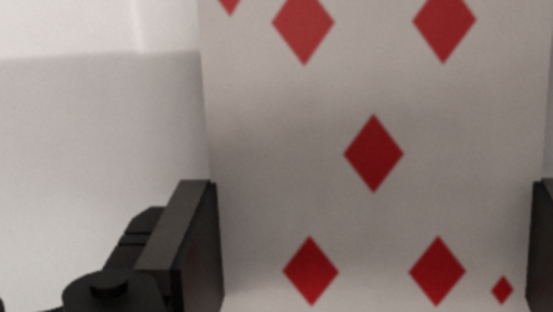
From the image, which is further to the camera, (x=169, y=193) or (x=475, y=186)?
(x=169, y=193)

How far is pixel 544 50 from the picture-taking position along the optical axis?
0.14m

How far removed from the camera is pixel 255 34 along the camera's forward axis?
0.14 metres

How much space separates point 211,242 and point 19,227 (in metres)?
0.06

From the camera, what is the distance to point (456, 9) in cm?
13.5

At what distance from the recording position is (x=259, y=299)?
0.16 metres

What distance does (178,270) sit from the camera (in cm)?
12.0

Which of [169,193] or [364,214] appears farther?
[169,193]

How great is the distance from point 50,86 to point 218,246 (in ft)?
0.16

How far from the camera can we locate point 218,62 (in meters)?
0.14

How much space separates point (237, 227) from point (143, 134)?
3.1 centimetres

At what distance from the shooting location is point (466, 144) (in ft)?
0.47

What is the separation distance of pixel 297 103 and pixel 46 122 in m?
0.06

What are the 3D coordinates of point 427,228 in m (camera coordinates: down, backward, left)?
(0.012, -0.148, -0.026)

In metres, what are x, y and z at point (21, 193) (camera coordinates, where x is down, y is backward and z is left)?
(0.008, -0.178, 0.051)

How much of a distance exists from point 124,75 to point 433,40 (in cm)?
6.1

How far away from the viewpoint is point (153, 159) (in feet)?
0.57

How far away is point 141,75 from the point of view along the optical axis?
167mm

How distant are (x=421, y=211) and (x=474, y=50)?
2.9cm

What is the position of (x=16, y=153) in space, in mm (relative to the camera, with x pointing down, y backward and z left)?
(0, -175, 51)

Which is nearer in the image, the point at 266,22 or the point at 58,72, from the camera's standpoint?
the point at 266,22
